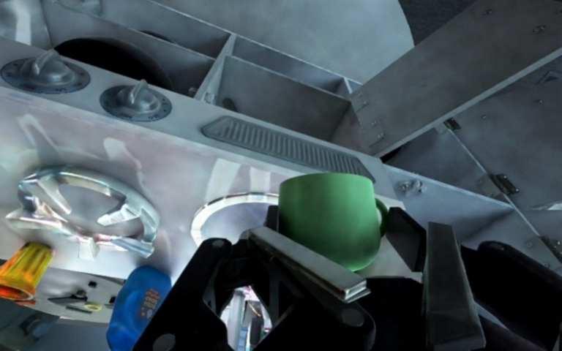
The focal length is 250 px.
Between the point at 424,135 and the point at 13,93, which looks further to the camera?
the point at 424,135

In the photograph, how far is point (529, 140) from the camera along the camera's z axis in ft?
1.540

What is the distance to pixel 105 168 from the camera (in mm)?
233

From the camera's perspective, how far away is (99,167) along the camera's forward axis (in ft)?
0.761

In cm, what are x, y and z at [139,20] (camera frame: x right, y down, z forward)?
(-27.0, -29.5, 47.9)

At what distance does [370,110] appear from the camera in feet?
1.290

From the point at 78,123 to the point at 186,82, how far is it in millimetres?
242

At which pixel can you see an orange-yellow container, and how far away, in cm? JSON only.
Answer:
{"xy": [23, 278], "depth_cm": 29.4}

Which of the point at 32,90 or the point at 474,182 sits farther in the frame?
the point at 474,182

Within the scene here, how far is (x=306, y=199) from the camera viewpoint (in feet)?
0.444

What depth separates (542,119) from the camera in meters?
0.490

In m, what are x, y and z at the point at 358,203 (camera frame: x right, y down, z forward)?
(0.041, 0.015, 0.134)

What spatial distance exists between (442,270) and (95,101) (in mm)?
275

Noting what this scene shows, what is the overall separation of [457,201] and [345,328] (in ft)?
1.321

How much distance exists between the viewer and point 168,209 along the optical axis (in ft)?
0.894

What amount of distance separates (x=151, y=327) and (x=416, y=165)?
657 mm

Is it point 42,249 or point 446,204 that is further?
point 446,204

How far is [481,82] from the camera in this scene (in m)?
0.281
